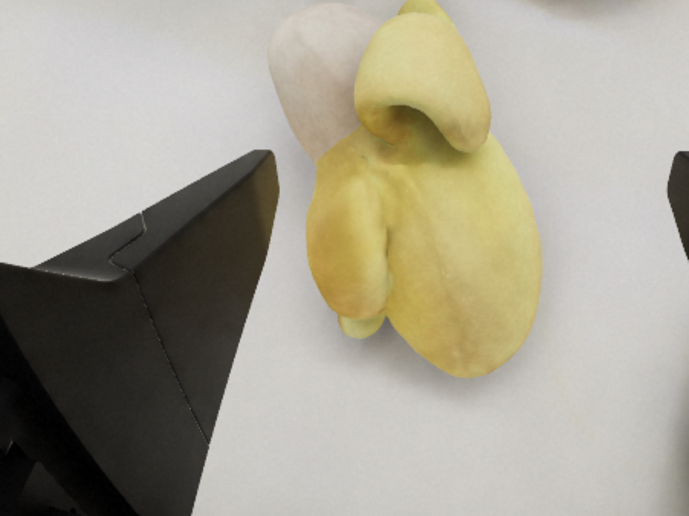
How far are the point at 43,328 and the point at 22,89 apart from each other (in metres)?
0.224

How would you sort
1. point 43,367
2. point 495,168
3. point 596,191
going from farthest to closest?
point 596,191, point 495,168, point 43,367

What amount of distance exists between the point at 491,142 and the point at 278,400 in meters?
0.116

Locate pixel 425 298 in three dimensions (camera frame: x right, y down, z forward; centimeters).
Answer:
(2.1, 1.1, 14.4)

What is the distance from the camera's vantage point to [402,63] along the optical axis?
0.119 metres

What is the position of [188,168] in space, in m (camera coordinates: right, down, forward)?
(-0.060, -0.032, 0.207)

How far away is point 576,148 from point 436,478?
129 mm

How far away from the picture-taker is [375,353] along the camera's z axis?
19.3cm

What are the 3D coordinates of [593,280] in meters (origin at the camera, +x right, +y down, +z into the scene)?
(0.087, 0.010, 0.183)

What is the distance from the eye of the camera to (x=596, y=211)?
0.184m

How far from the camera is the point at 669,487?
0.174 m

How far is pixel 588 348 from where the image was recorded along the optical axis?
0.182m

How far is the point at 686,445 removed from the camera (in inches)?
6.87

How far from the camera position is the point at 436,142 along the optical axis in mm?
137

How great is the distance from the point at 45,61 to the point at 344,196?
0.571 ft

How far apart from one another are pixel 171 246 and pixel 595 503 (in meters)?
0.179

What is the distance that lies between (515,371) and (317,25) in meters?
0.130

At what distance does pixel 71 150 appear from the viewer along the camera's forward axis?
216 millimetres

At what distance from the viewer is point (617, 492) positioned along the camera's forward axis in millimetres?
178

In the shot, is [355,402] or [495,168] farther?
[355,402]

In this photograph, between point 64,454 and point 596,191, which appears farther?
point 596,191

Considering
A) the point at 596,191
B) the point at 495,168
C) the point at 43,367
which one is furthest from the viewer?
the point at 596,191
